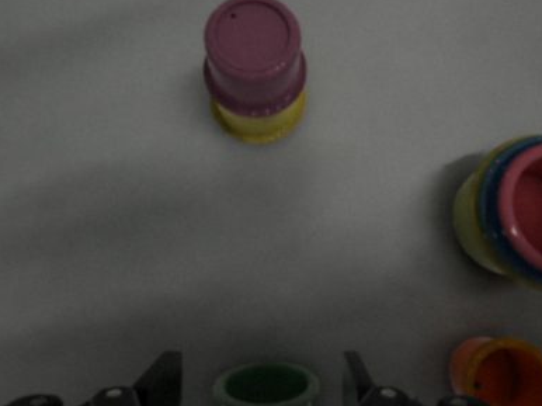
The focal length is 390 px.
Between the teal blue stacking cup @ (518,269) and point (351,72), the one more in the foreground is the teal blue stacking cup @ (518,269).
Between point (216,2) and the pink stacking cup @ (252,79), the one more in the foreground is the pink stacking cup @ (252,79).
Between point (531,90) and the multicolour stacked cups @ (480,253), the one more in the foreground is the multicolour stacked cups @ (480,253).
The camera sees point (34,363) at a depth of 247 mm.
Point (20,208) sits 261 mm from the camera.
